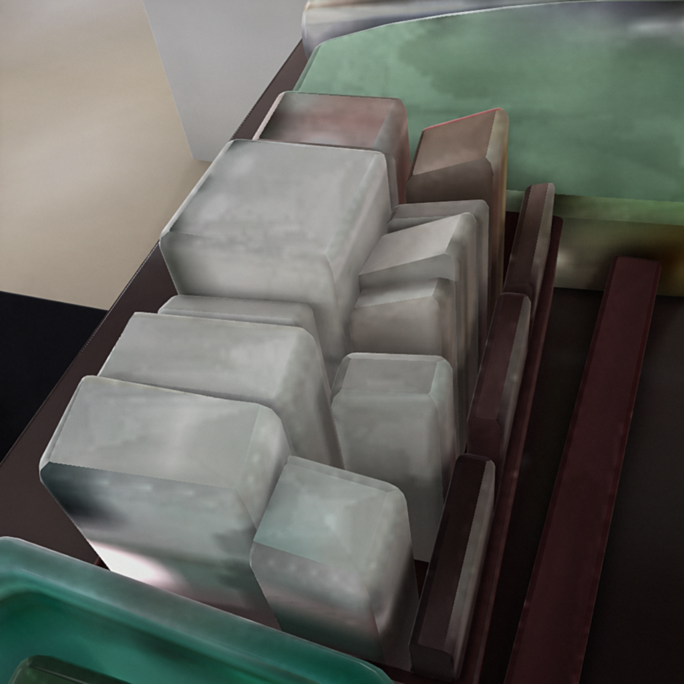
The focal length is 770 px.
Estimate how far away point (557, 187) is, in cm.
24.2
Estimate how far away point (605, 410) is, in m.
0.206
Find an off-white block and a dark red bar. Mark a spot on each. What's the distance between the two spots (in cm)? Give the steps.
Off-white block: at (411, 254), depth ≈ 17.3 cm
Dark red bar: at (576, 513), depth ≈ 18.8 cm
Offset in the image plane ≈ 7.4 cm
Depth offset = 18.8 - 17.3 = 1.5 cm
Distance = √(offset in the image plane² + depth offset²) = √(7.4² + 1.5²) = 7.6 cm
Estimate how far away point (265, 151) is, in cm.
19.3
